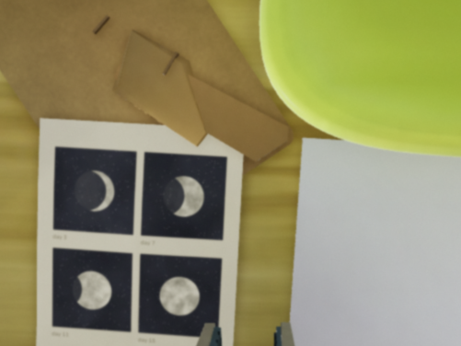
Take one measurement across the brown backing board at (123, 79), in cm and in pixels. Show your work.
Physical size ≈ 13.9 cm
Opposite edges: (64, 119), (218, 17)
Size in the image = √((218 - 64)² + (119 - 17)²) = 185 px
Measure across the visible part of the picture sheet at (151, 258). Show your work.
Physical size ≈ 15.4 cm
Opposite edges: (36, 253), (237, 263)
Size in the image = √((237 - 36)² + (263 - 253)²) = 201 px
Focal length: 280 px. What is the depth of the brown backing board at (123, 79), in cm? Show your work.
Depth = focal length · physical size / size in the image = 280 · 13.9 / 185 = 21.0 cm
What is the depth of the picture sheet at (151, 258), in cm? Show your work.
Depth = focal length · physical size / size in the image = 280 · 15.4 / 201 = 21.5 cm
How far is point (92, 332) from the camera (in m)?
0.220
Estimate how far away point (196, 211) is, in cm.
21.3
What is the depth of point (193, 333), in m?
0.218
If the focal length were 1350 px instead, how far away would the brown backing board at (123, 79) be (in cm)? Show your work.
Depth = focal length · physical size / size in the image = 1350 · 13.9 / 185 = 101.4 cm
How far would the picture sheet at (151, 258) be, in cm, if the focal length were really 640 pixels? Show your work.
Depth = focal length · physical size / size in the image = 640 · 15.4 / 201 = 49.0 cm
